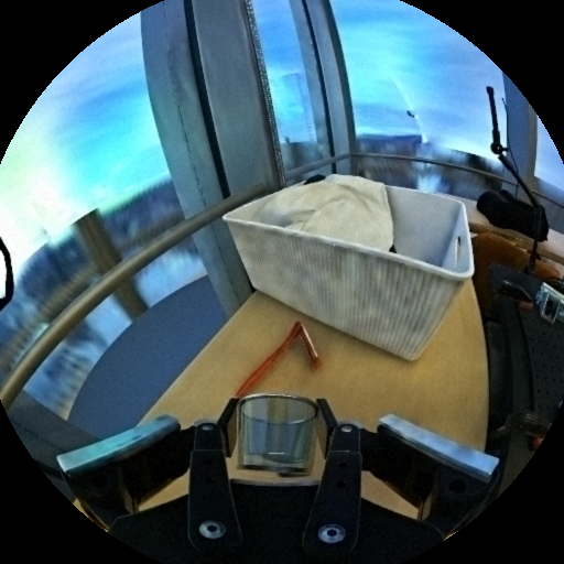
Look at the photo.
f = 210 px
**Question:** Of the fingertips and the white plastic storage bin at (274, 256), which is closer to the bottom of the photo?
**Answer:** The fingertips.

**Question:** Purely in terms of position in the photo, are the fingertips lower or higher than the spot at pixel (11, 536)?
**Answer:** Higher.

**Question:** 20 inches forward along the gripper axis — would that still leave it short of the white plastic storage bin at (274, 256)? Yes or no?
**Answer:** No.

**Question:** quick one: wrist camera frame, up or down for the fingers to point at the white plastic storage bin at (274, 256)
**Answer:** Up.

